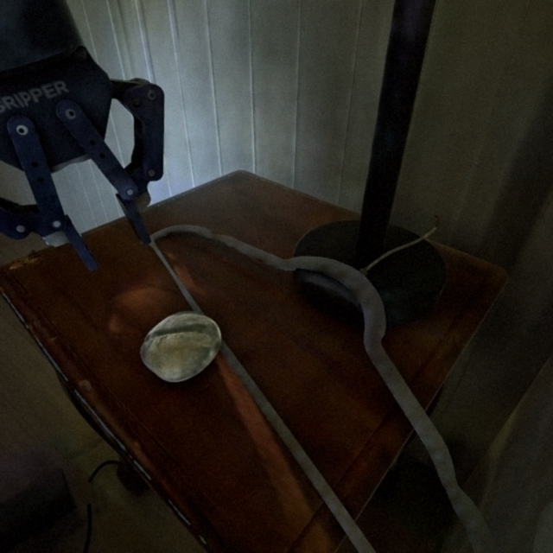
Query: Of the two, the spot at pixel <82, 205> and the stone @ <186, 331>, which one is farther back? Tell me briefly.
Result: the spot at pixel <82, 205>
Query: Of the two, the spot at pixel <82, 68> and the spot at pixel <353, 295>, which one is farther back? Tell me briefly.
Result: the spot at pixel <353, 295>
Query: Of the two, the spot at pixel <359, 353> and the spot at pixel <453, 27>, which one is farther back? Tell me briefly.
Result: the spot at pixel <453, 27>
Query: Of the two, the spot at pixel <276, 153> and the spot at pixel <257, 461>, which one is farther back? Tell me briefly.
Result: the spot at pixel <276, 153>
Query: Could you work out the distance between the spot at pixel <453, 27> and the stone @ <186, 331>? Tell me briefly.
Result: About 39.1 cm, straight-line.
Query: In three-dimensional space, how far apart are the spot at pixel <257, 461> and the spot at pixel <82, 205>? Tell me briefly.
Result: They're about 113.6 cm apart.
